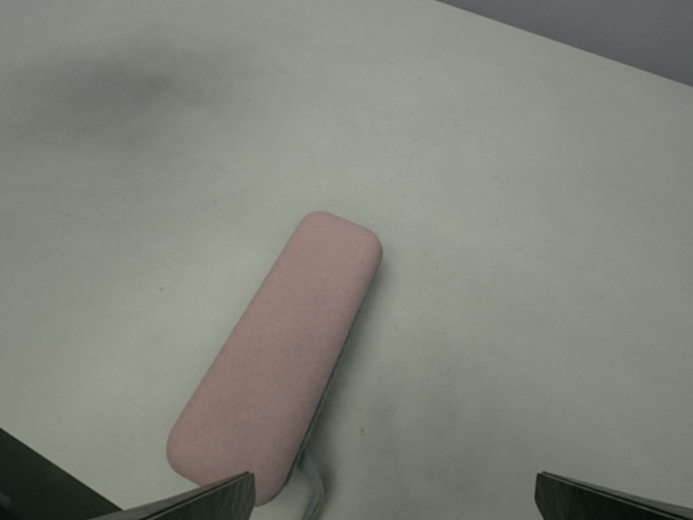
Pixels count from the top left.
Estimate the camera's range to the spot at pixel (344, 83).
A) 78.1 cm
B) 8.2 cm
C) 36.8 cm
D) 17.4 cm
C) 36.8 cm
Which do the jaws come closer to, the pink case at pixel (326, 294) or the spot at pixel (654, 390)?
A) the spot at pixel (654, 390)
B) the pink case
B) the pink case
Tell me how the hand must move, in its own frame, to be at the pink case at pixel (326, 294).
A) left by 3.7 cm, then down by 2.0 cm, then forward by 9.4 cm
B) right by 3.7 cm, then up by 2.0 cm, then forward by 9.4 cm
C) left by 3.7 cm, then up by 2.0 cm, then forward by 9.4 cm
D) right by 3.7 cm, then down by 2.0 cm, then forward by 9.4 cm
C) left by 3.7 cm, then up by 2.0 cm, then forward by 9.4 cm
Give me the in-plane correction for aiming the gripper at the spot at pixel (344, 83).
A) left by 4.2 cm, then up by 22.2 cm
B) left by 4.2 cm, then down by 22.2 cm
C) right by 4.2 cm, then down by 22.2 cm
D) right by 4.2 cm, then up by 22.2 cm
A) left by 4.2 cm, then up by 22.2 cm
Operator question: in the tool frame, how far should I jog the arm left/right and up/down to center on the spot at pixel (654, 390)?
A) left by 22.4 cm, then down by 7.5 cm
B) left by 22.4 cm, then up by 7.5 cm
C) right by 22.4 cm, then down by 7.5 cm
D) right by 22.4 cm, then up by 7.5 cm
C) right by 22.4 cm, then down by 7.5 cm
